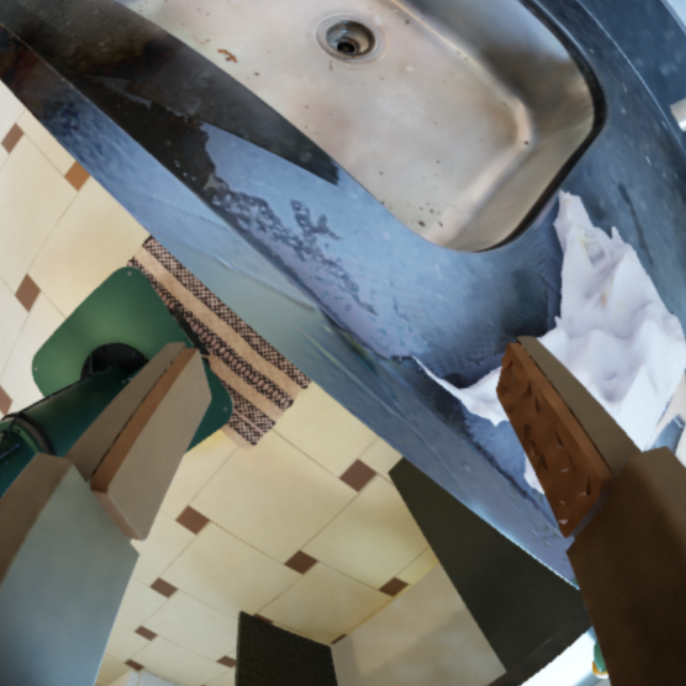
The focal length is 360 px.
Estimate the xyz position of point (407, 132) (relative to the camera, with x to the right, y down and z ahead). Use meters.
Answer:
(0.078, -0.259, 0.380)

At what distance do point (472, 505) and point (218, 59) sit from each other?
55.7cm

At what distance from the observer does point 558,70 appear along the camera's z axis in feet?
0.95

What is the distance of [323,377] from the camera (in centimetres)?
22.1

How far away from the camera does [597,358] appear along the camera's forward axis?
23.4cm

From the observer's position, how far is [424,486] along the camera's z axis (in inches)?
40.61

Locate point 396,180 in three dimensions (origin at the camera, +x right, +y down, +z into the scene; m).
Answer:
(0.061, -0.189, 0.381)

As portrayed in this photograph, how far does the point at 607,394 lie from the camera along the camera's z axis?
23.7 cm

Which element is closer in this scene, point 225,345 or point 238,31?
point 238,31

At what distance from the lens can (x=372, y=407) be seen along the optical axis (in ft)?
0.75

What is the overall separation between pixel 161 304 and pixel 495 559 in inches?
39.28

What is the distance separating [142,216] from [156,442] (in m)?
0.20

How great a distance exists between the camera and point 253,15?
323 millimetres

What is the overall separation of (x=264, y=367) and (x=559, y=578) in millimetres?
986

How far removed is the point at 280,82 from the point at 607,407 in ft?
1.58

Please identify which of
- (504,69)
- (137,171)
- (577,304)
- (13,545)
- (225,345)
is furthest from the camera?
(225,345)

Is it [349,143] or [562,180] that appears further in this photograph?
[349,143]

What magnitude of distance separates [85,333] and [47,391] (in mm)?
237

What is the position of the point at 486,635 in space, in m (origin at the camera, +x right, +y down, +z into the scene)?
(0.285, 0.586, 0.502)

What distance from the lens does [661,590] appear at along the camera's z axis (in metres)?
0.02

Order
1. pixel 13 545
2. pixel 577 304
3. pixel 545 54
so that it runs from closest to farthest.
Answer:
pixel 13 545 < pixel 577 304 < pixel 545 54

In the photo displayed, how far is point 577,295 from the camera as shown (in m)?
0.26

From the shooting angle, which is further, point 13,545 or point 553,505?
point 553,505
